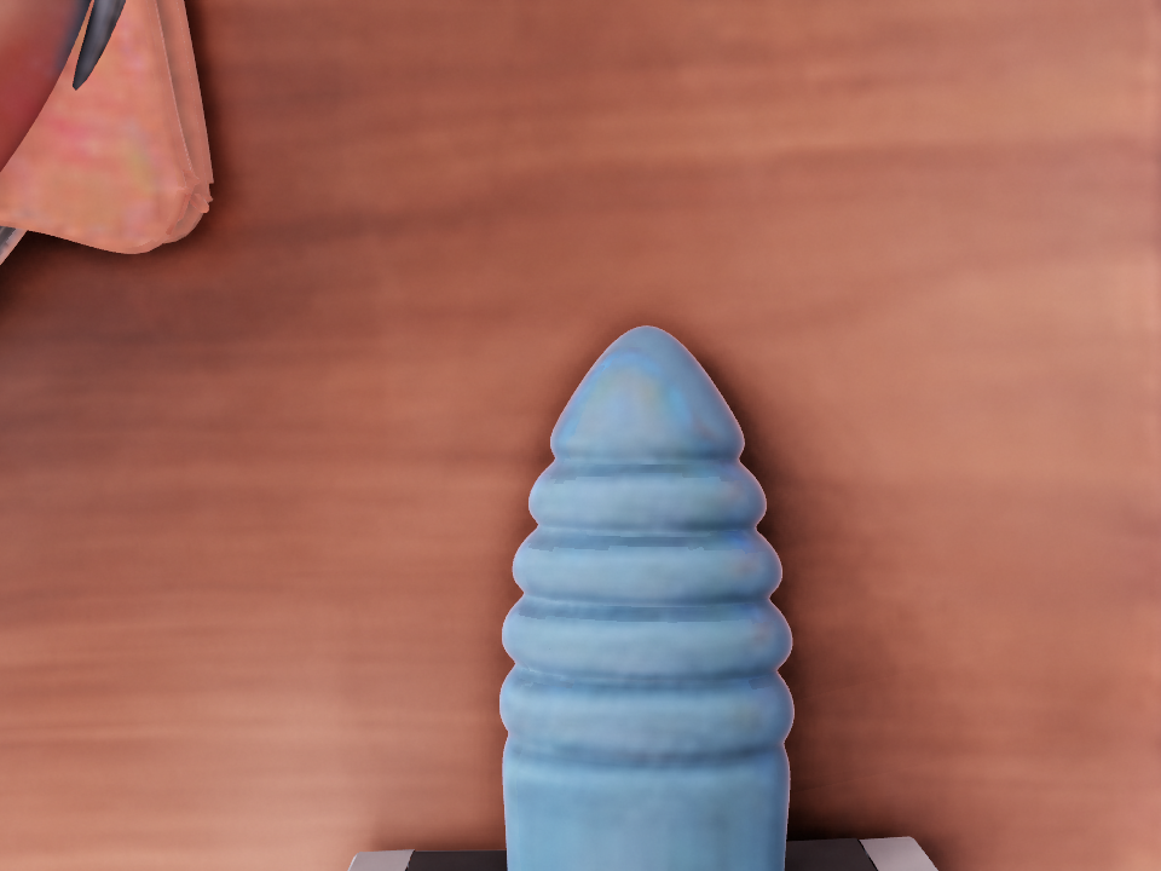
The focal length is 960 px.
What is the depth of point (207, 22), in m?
0.083
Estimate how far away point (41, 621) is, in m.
0.086
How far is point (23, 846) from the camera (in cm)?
8.7
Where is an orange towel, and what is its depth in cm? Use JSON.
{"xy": [97, 144], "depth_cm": 7.7}
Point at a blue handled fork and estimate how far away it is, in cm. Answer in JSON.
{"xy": [594, 774], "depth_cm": 7.0}
